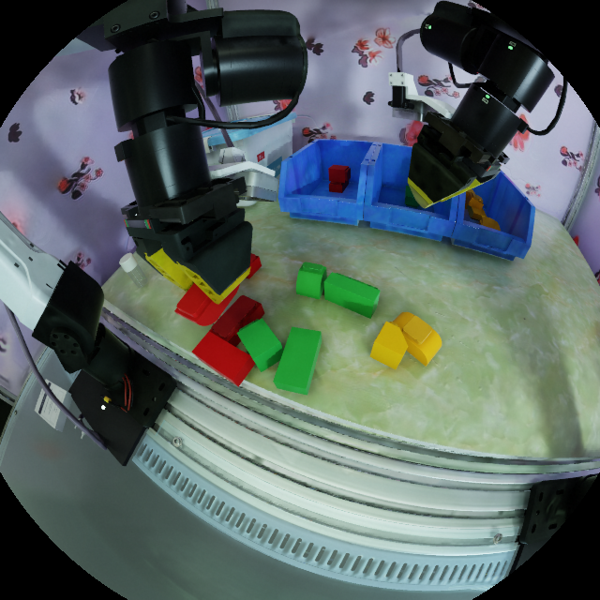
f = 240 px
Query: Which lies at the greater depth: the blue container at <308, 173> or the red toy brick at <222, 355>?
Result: blue container
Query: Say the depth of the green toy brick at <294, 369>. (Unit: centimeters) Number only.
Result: 21.9
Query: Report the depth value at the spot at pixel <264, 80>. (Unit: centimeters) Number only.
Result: 10.0
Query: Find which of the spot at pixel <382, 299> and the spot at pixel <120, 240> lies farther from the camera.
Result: spot at pixel <120, 240>
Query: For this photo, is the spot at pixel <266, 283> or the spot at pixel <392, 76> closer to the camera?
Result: spot at pixel <392, 76>
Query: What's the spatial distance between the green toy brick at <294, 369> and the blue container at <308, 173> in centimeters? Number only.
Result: 42.5
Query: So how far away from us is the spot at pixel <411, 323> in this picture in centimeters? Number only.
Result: 23.6
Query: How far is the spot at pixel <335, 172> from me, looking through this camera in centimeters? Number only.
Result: 47.2
